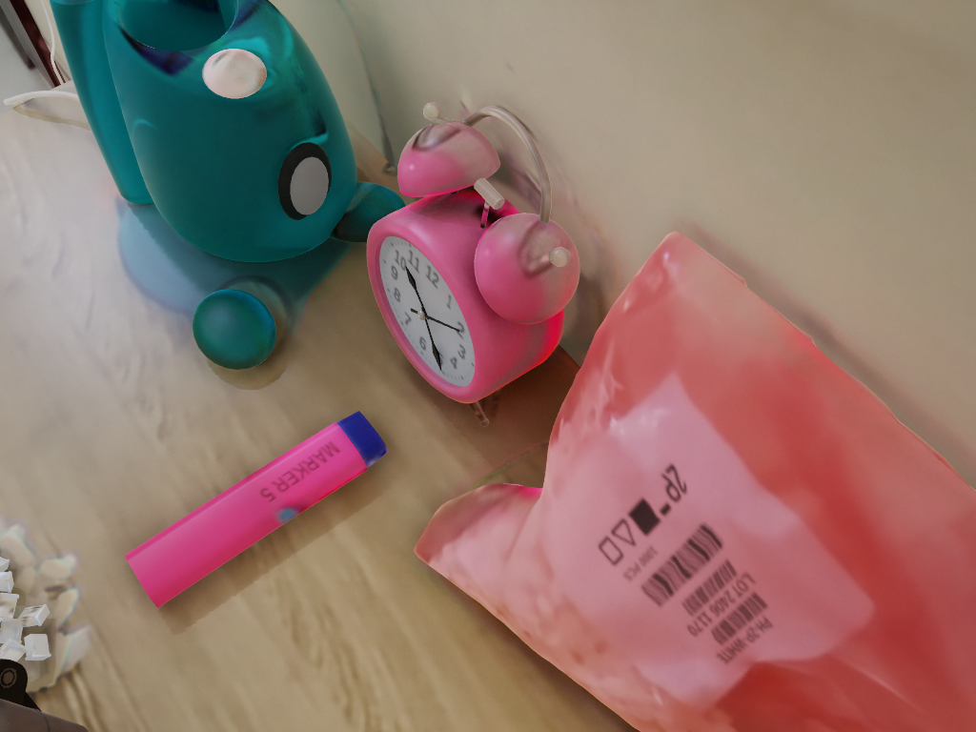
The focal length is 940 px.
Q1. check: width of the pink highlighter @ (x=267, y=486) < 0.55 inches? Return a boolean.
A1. False

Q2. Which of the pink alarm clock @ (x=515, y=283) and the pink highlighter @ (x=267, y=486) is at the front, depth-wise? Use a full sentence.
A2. Of the pink alarm clock @ (x=515, y=283) and the pink highlighter @ (x=267, y=486), nearest the camera position is the pink alarm clock.

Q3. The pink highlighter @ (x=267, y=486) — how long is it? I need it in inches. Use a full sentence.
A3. The span of the pink highlighter @ (x=267, y=486) along its longest direction is 4.3 inches.

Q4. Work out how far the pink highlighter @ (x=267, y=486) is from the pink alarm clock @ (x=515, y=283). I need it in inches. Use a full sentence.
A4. The 3D distance between the pink highlighter @ (x=267, y=486) and the pink alarm clock @ (x=515, y=283) comes to 5.5 inches.

